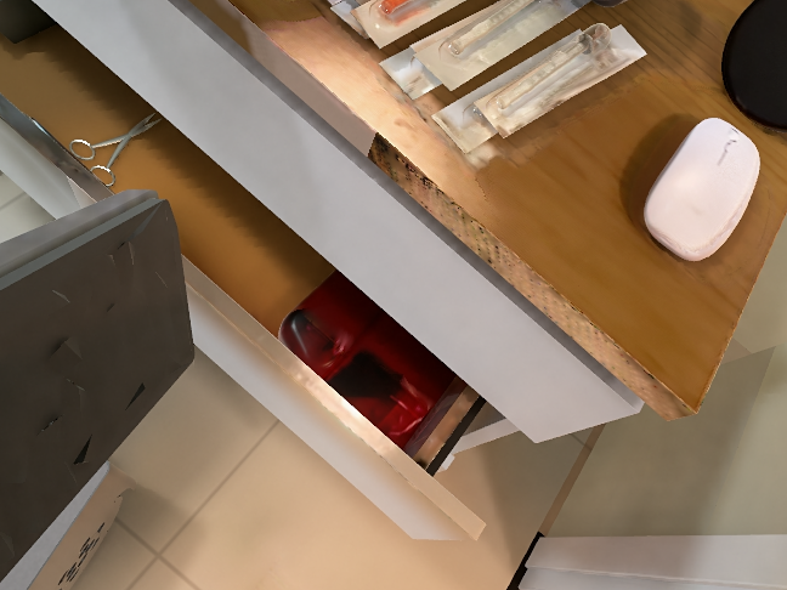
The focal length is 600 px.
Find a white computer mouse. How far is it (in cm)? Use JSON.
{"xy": [714, 149], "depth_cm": 36.1}
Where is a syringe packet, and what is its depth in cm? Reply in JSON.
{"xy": [559, 73], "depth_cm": 35.6}
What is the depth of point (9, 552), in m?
0.05
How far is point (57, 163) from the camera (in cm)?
45.8
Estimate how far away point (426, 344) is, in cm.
47.0
